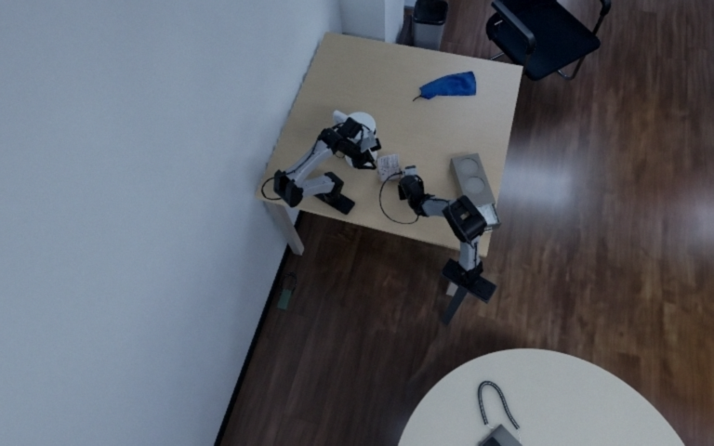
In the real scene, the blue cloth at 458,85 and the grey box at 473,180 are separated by 0.56 m, point to point.
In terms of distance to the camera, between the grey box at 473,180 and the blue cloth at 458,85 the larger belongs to the blue cloth.
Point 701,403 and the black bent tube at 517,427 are 1.34 m apart.
